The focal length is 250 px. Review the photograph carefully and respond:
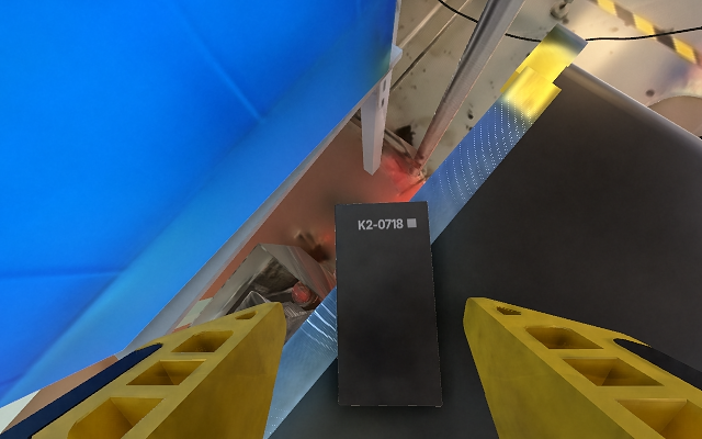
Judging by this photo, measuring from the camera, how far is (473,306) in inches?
3.23

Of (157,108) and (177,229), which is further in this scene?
(177,229)

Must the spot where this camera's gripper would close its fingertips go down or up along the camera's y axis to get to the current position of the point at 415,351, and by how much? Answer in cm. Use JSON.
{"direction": "down", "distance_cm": 2.4}

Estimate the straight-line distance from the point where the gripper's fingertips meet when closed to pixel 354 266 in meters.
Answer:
0.029

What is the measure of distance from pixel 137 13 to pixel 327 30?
13.7cm

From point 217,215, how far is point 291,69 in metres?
0.166

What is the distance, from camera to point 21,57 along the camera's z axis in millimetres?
96

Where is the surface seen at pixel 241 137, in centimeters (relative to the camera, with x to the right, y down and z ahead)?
(-9.5, -7.1, 21.8)

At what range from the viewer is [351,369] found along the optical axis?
111 mm

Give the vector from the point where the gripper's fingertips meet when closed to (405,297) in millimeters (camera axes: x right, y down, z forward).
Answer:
(17, 2, 22)

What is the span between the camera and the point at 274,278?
2.265 ft

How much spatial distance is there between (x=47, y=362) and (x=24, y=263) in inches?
5.87

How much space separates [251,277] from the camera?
664 millimetres

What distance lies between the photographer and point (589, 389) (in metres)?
0.043

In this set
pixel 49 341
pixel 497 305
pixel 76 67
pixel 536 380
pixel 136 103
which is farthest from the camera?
pixel 49 341

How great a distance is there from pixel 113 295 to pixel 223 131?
0.187 metres

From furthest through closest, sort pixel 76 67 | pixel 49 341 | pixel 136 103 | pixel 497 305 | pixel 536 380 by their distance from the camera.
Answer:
1. pixel 49 341
2. pixel 136 103
3. pixel 76 67
4. pixel 497 305
5. pixel 536 380

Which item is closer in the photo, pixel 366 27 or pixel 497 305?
pixel 497 305

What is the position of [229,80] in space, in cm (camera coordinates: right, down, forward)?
(-8.2, -9.4, 17.1)

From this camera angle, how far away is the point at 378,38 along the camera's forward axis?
0.900 ft

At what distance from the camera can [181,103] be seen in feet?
0.514

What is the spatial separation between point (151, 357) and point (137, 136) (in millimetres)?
147

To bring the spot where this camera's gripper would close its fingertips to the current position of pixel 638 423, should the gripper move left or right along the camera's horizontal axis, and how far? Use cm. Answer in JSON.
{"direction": "right", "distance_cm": 3.4}

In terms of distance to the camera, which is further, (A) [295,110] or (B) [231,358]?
(A) [295,110]

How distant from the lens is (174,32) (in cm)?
12.8

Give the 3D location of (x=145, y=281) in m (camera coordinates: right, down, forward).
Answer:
(-0.208, 0.063, 0.254)

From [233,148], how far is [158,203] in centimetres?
7.2
